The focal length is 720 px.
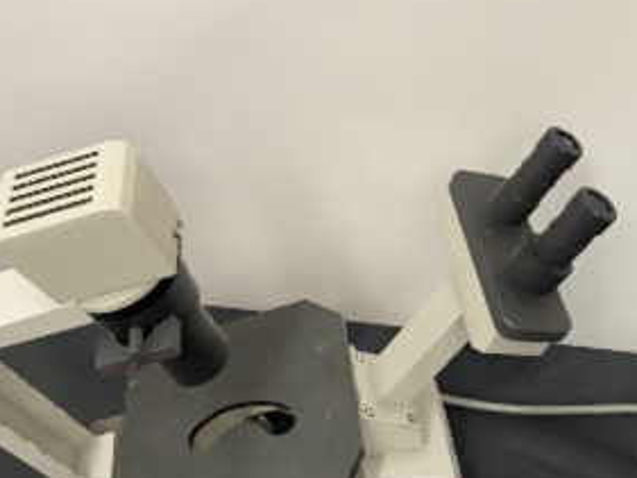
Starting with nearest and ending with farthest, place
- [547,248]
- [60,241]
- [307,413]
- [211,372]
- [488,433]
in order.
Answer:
[60,241]
[547,248]
[211,372]
[307,413]
[488,433]

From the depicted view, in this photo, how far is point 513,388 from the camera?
2.330ft

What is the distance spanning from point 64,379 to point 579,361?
58.9 centimetres

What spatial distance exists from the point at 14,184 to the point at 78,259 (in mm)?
52

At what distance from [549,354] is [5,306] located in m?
0.512

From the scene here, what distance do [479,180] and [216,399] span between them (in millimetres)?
265

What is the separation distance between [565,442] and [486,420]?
0.078m

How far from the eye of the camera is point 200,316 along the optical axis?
47.1cm

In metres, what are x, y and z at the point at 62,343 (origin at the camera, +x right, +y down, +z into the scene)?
(-0.309, 0.127, 0.929)

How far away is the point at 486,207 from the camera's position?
47.7cm

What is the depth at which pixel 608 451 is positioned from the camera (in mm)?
644

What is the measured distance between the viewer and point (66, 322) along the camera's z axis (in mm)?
420

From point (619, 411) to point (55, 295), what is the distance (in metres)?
0.511

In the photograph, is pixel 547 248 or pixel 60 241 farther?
pixel 547 248

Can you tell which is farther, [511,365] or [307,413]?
[511,365]

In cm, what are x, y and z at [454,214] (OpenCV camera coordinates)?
(9.6, -1.7, 49.2)

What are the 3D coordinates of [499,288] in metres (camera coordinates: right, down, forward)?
(0.110, 0.030, 0.427)

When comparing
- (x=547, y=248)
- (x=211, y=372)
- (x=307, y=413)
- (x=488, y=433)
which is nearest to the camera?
(x=547, y=248)

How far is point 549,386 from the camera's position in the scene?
700 millimetres

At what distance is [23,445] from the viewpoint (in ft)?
1.686

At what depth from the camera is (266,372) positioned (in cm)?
57.8

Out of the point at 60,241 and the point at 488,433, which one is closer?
the point at 60,241

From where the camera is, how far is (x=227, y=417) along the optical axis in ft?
2.188
